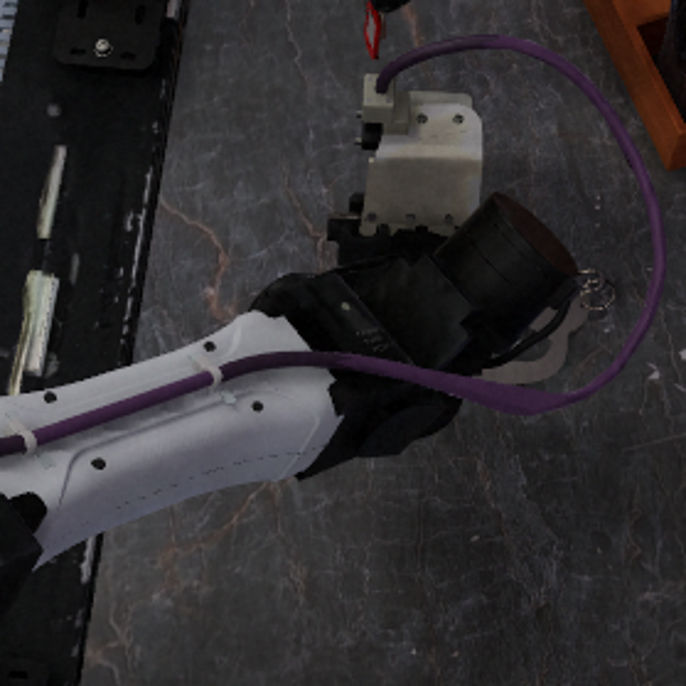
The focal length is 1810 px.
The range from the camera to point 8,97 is 124 cm.
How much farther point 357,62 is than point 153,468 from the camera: 55 cm.
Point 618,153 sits 122 cm from the camera.
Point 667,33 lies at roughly 120 cm from the camera.
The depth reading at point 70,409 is 69 cm.
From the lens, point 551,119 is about 123 cm away.
